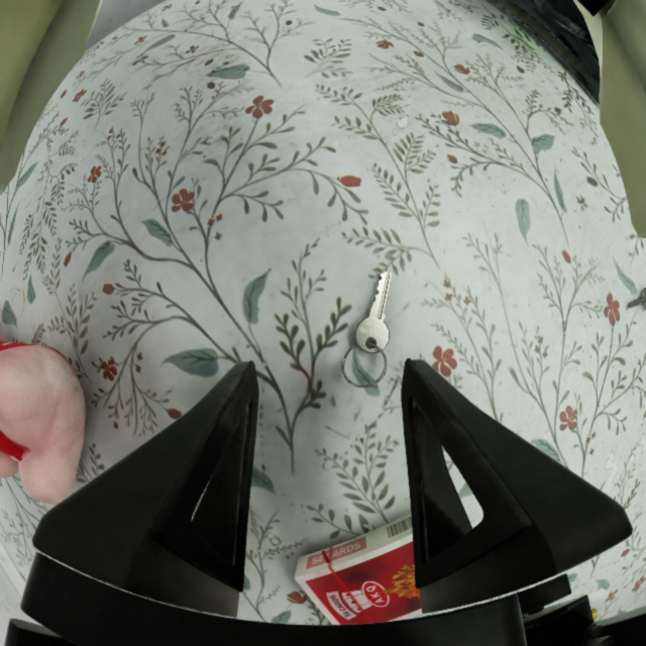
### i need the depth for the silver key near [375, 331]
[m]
0.143

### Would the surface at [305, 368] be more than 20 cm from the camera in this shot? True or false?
False.

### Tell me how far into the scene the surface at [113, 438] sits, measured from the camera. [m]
0.151

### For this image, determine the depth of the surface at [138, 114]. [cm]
16.9

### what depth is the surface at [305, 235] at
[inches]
6.0

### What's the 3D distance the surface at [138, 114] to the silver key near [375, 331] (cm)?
22.4

